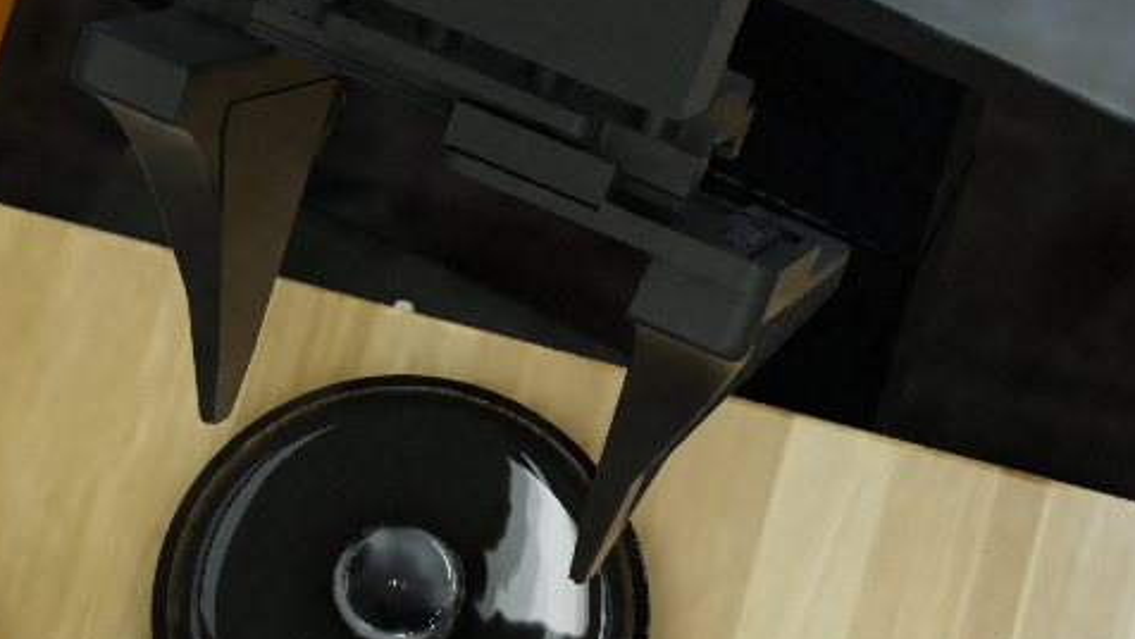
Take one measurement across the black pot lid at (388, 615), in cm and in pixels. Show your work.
Real size ≈ 12.2 cm
Edge pixels: (150, 615), (650, 615)
Size in pixels = 650 - 150 = 500 px
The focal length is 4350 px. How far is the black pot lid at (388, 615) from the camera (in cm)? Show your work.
Distance from the camera = focal length × real size / size in pixels = 4350 × 12.2 / 500 = 106.1 cm
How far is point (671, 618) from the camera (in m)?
1.075
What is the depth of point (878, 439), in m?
1.089
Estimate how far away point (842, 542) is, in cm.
108.1
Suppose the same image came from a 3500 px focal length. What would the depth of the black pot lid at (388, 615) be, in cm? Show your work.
Distance from the camera = focal length × real size / size in pixels = 3500 × 12.2 / 500 = 85.4 cm
